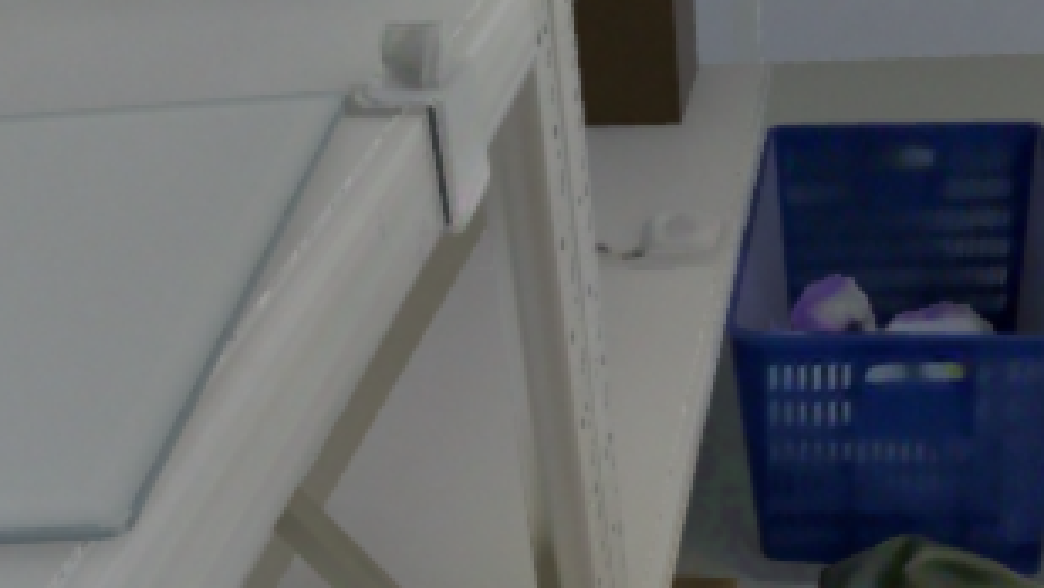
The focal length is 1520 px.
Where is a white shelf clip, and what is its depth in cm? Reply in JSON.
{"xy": [454, 133], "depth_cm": 60.5}
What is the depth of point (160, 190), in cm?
53.5
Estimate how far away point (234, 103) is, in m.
0.610
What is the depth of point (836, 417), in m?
1.631
